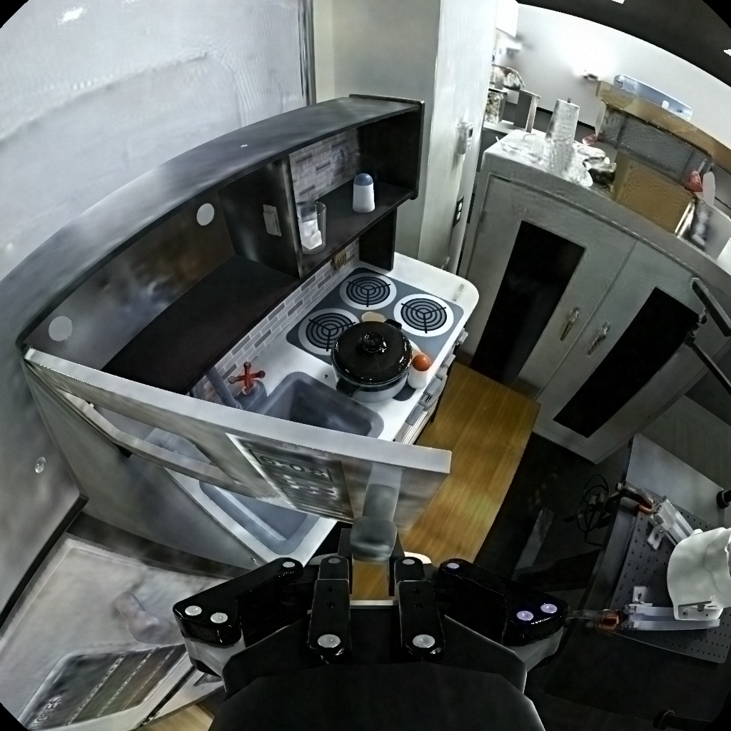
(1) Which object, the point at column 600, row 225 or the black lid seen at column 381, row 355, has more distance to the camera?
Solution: the point at column 600, row 225
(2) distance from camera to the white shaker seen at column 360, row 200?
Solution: 480 mm
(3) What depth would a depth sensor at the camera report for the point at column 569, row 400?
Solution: 1160 mm
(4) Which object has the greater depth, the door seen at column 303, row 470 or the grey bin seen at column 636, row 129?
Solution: the grey bin
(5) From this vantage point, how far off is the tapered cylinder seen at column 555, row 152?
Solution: 652 mm
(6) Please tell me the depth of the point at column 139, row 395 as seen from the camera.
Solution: 128 mm
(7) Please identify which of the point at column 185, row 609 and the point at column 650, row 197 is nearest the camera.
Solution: the point at column 185, row 609
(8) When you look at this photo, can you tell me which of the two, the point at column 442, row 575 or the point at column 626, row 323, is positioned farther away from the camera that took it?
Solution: the point at column 626, row 323
